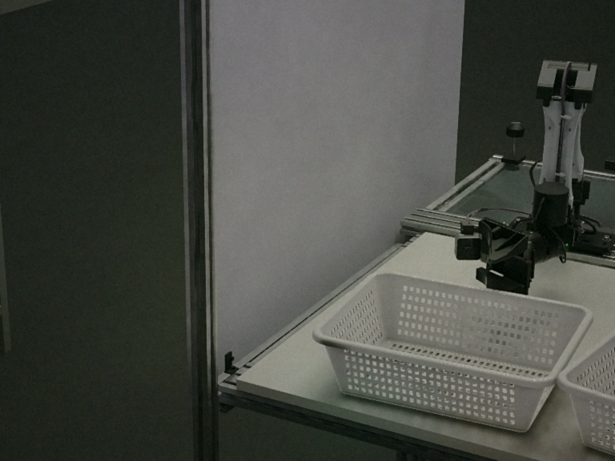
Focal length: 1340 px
(1) How far is the white plastic basket @ x=526, y=406 from me, looking through this camera?
Solution: about 1.83 m
(2) I'd like the distance from the camera to point x=393, y=287.
Solution: about 2.13 m
(3) Depth reading at point x=344, y=52?
Solution: about 2.32 m
(4) Report the depth value at point x=512, y=407.
Solution: about 1.94 m
